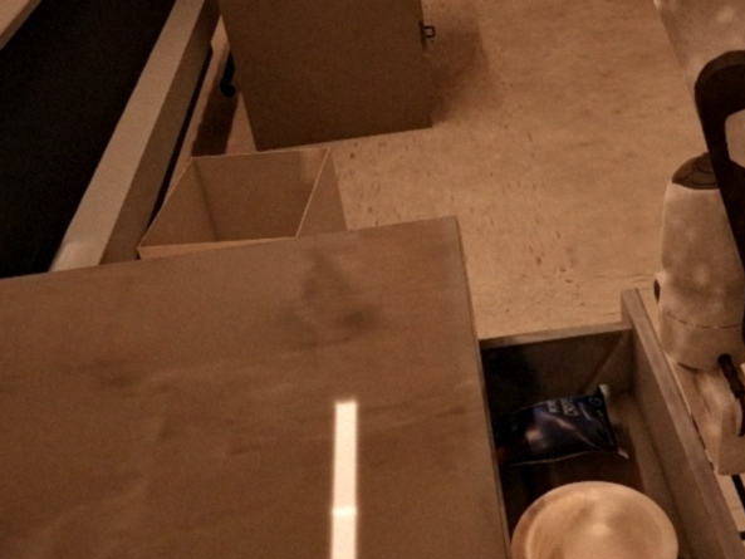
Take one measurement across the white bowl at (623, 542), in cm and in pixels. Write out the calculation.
True size ≈ 15.0 cm
Edges: (511, 542), (677, 542)
Apparent size = 677 - 511 = 166 px
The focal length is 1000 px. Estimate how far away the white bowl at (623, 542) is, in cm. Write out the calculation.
Distance from the camera = focal length * true size / apparent size = 1000 * 15.0 / 166 = 90.4 cm
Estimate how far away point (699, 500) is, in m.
0.882
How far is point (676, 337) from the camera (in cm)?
85.0
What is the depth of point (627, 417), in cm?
110.7
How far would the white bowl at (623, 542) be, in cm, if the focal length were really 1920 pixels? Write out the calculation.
Distance from the camera = focal length * true size / apparent size = 1920 * 15.0 / 166 = 173.5 cm
